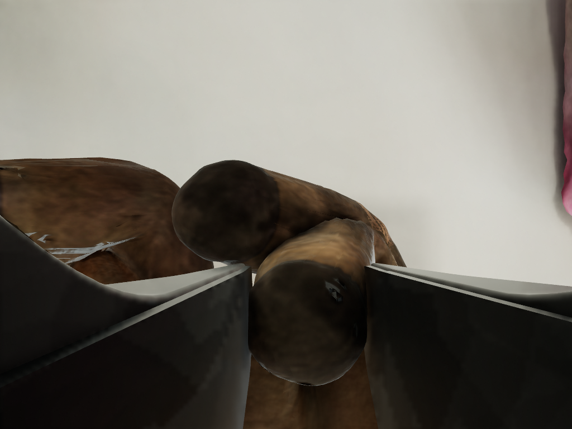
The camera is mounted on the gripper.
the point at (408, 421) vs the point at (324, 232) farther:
the point at (324, 232)
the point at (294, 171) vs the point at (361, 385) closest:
the point at (361, 385)
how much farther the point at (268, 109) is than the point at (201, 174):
169 mm
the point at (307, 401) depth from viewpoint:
125 mm
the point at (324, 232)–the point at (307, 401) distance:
37 mm
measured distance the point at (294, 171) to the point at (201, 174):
166 mm
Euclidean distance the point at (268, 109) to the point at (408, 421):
222 mm
